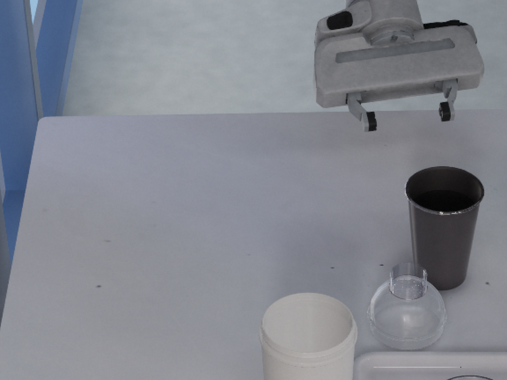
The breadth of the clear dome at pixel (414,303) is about 0.09 meters.
